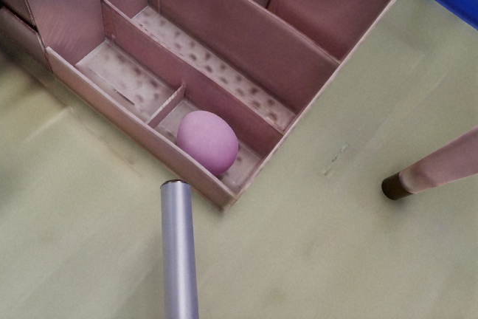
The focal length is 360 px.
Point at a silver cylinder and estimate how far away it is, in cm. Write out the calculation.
Position in the image: (181, 213)
Endpoints: (162, 250), (194, 248)
Size in the image = √((194 − 162)² + (250 − 248)²) = 32 px
True size ≈ 1.3 cm
Depth = focal length × true size ÷ size in the image = 360 × 1.3 ÷ 32 = 14.6 cm
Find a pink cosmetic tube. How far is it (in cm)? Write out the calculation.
Position in the image: (449, 156)
Endpoints: (436, 150), (454, 180)
Size in the image = √((454 − 436)² + (180 − 150)²) = 35 px
True size ≈ 2.2 cm
Depth = focal length × true size ÷ size in the image = 360 × 2.2 ÷ 35 = 22.6 cm
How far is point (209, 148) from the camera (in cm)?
22.5
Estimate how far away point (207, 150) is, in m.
0.226
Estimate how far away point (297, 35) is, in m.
0.233
